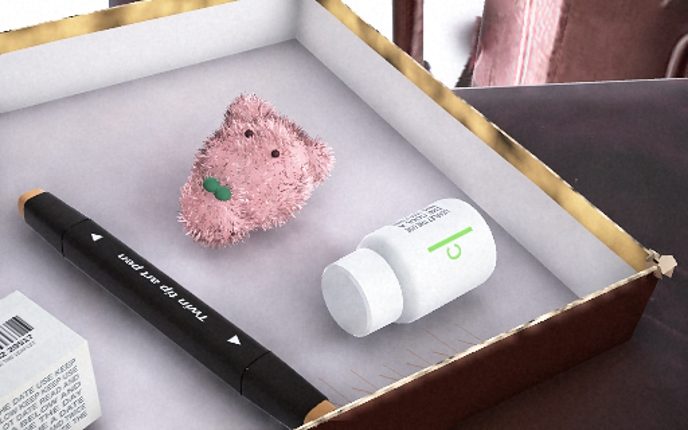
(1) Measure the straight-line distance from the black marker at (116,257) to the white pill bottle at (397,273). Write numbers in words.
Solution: Ninety-seven millimetres.
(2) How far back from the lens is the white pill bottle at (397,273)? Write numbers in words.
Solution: Three hundred nineteen millimetres.
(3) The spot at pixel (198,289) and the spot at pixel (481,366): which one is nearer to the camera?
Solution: The spot at pixel (481,366).
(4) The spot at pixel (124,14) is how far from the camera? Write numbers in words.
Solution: Four hundred thirty-four millimetres.
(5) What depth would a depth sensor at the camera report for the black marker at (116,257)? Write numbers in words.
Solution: Three hundred thirty-six millimetres.
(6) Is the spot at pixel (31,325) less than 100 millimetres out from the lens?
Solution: No.
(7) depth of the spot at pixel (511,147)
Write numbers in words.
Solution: Three hundred sixty-eight millimetres.
